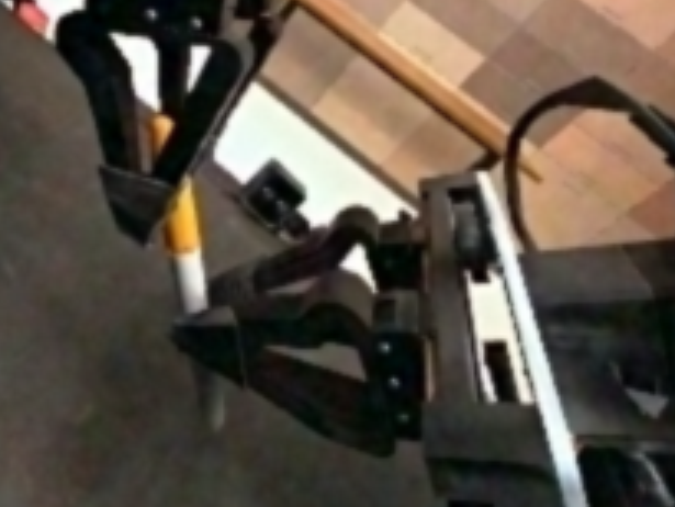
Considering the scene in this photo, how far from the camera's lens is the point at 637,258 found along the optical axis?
191 millimetres

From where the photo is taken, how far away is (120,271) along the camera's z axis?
33.4 centimetres

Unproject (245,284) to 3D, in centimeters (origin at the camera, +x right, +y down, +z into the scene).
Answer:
(-4.2, 0.9, 22.0)

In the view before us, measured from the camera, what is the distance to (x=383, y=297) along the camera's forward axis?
182 mm

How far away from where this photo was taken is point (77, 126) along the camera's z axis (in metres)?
0.397

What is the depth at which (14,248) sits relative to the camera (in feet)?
0.909

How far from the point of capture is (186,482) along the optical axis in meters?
0.283

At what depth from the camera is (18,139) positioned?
33.2cm

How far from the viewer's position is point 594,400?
7.66 inches

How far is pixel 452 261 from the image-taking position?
0.194m
